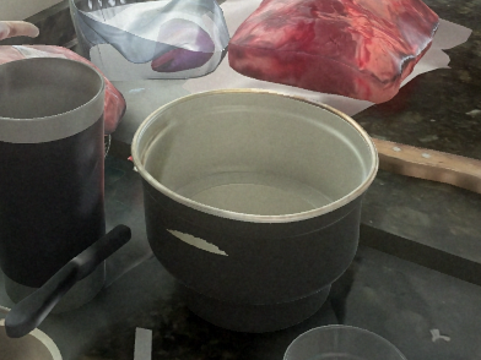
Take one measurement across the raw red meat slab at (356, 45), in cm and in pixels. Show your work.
Actual size ~ 19.2 cm
Edge pixels: (260, 4), (413, 70)
Size in pixels = sqrt((413 - 260)**2 + (70 - 4)**2) = 167 px
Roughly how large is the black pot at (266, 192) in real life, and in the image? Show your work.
Actual size ~ 19.3 cm
Edge pixels: (210, 323), (271, 90)
Size in pixels = sqrt((271 - 210)**2 + (323 - 90)**2) = 241 px
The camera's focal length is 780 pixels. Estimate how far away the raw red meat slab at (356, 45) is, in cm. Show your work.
Distance from the camera = focal length * actual size / size in pixels = 780 * 19.2 / 167 = 89.7 cm
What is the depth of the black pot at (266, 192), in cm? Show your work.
Distance from the camera = focal length * actual size / size in pixels = 780 * 19.3 / 241 = 62.5 cm
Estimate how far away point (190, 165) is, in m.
0.665
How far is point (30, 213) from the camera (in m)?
0.549
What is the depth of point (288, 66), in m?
0.854
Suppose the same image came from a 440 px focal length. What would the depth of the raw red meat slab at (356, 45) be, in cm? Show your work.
Distance from the camera = focal length * actual size / size in pixels = 440 * 19.2 / 167 = 50.6 cm
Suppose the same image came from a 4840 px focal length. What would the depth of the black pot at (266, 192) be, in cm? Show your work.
Distance from the camera = focal length * actual size / size in pixels = 4840 * 19.3 / 241 = 387.6 cm
